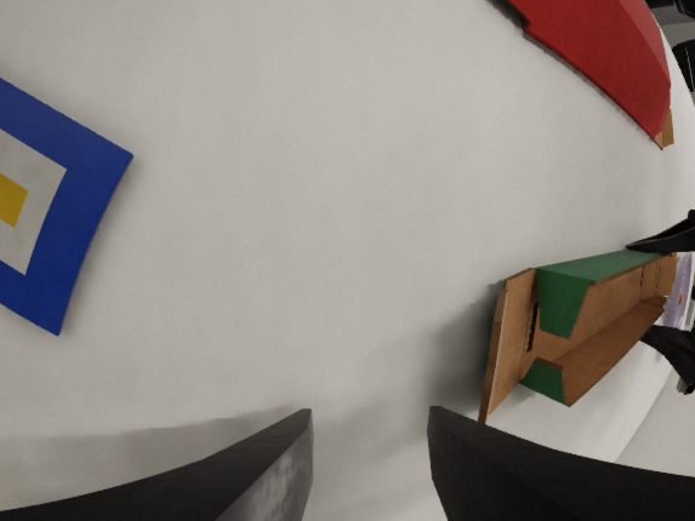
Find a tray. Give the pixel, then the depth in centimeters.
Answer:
(591, 328), 18.0 centimeters

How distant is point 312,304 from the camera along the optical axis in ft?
0.298

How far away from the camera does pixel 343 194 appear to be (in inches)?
3.55

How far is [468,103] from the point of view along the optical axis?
10.6 centimetres

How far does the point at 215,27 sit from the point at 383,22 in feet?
0.167

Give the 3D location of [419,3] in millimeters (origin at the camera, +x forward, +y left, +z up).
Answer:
(91, -24, 88)

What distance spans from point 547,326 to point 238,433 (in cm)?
11.9

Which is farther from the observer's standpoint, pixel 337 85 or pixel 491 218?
pixel 491 218

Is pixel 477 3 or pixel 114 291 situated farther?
pixel 477 3

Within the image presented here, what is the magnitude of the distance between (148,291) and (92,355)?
23mm

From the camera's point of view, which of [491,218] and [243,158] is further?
[491,218]

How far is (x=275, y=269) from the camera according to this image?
0.085 m

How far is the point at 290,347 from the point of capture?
3.53 inches

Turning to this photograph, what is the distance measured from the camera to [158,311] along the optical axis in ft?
0.237

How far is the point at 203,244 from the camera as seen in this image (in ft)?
0.248

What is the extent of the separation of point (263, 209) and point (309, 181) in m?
0.014

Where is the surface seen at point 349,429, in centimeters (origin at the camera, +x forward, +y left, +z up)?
(10.3, -0.1, -5.6)

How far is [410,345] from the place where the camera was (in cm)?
10.9
